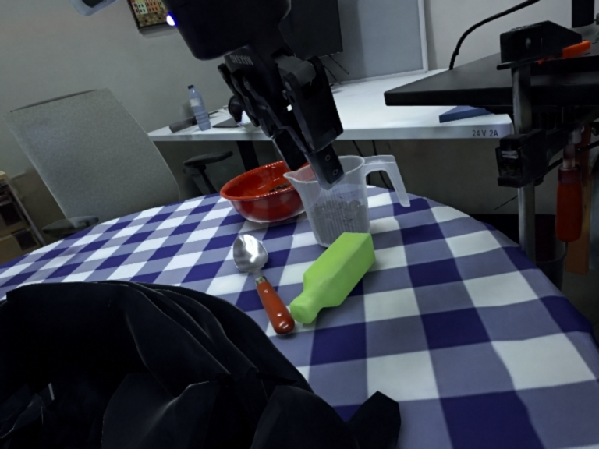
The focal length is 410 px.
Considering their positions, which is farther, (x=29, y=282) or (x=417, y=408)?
(x=29, y=282)

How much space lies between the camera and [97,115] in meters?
1.585

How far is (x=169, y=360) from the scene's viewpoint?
7.82 inches

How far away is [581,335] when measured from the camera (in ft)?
0.886

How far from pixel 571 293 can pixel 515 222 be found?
1.538 ft

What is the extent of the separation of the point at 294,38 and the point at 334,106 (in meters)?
1.743

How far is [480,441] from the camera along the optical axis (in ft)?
0.728

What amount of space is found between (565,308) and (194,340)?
26.2 centimetres

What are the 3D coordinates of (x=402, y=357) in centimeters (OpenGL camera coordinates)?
(7.3, -9.4, -29.2)

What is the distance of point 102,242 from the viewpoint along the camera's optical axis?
2.351 ft

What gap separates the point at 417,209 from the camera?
1.673 feet

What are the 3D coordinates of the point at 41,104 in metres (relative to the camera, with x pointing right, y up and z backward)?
(-0.932, 0.436, -1.487)

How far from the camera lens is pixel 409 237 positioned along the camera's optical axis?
45.0 cm

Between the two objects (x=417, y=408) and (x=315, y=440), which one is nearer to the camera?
(x=315, y=440)

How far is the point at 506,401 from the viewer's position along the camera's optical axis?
0.786 ft

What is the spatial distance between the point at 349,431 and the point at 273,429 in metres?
0.037

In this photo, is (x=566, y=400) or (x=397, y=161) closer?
(x=566, y=400)
